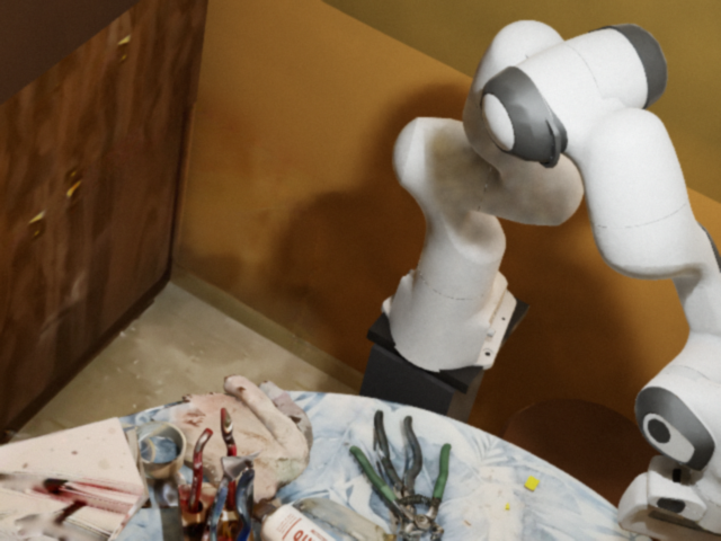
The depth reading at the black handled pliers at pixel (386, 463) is 2.07 metres.
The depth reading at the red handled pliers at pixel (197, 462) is 1.86 metres.
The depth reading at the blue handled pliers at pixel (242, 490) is 1.79 metres.
